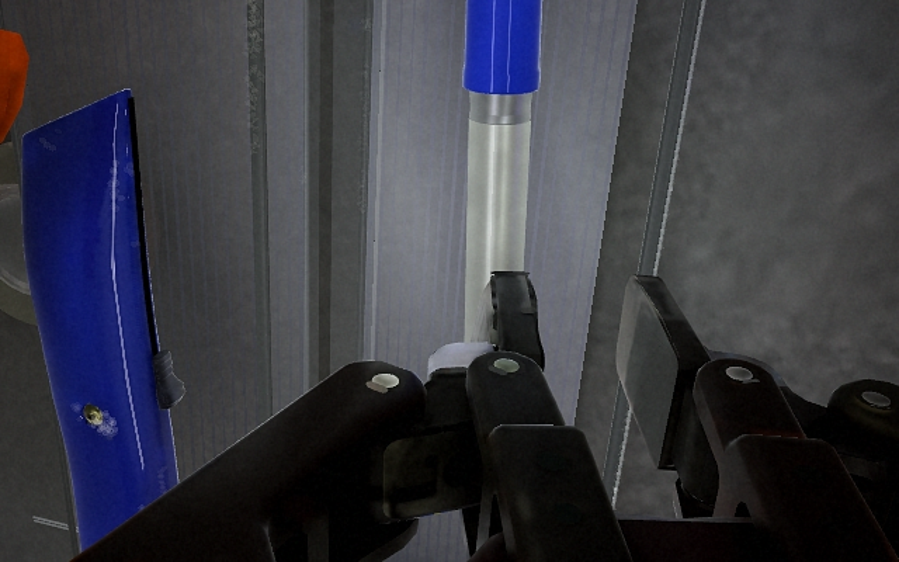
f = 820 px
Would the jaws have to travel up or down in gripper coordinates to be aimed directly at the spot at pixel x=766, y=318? Down
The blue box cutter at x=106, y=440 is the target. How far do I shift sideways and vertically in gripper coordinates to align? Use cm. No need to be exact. 11 cm to the left, 4 cm down
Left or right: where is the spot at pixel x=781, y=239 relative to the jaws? Right
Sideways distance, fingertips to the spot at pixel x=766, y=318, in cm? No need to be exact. 6 cm to the right
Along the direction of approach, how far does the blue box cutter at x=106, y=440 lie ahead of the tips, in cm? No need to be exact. Roughly 2 cm
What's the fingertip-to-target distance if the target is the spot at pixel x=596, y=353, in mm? Roughly 60 mm
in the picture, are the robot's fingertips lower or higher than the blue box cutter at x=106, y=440 Higher
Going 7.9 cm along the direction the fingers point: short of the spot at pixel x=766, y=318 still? No
